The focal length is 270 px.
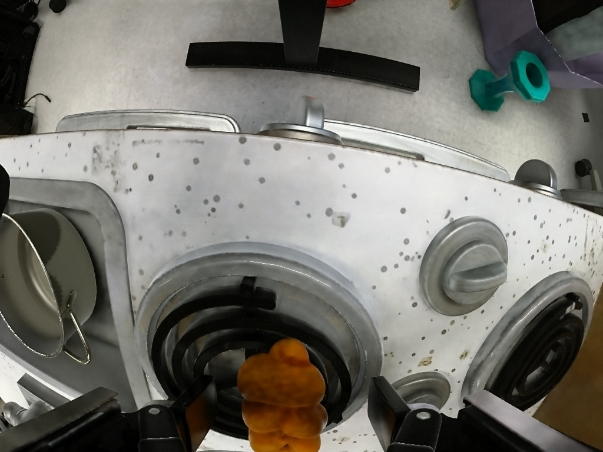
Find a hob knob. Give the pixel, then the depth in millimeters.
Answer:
(465,269), 111 millimeters

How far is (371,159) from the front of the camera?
111 mm

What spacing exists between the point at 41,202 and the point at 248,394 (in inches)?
6.17

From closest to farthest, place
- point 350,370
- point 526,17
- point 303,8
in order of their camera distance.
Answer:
point 350,370 < point 303,8 < point 526,17

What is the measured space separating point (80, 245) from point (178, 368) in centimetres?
14.6

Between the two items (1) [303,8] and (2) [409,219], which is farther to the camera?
(1) [303,8]

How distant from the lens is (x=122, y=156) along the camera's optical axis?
0.357 feet

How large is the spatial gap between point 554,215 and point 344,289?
0.139m

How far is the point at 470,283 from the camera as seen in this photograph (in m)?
0.104

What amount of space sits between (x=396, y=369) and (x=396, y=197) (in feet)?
0.319

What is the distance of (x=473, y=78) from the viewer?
59.5 cm

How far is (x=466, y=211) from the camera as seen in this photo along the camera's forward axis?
116 mm

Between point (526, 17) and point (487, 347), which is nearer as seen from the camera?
point (487, 347)

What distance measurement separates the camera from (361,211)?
0.379ft

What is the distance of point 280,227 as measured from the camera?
0.383ft

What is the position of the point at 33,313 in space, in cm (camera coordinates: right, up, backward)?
(-27.3, -8.9, -17.4)

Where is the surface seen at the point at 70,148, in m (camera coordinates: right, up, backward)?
(-0.124, 0.042, -0.106)

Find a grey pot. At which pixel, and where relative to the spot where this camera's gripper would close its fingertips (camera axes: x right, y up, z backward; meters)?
(57, 285), offset (-0.168, 0.035, -0.021)

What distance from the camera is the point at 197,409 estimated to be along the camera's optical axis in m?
0.083
